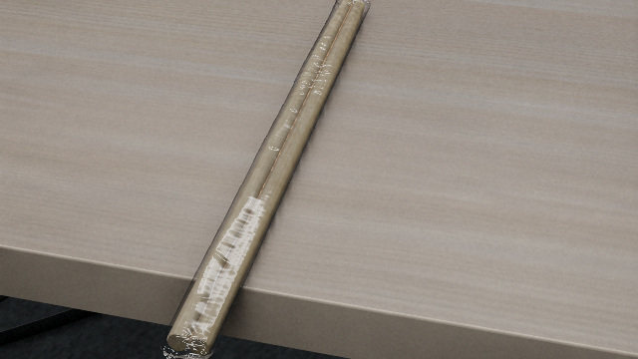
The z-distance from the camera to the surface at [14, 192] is 37.4 cm.
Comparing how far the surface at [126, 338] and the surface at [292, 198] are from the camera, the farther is the surface at [126, 338].
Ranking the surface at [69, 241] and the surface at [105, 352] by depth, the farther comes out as the surface at [105, 352].
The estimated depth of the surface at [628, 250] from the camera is 34.3 cm.
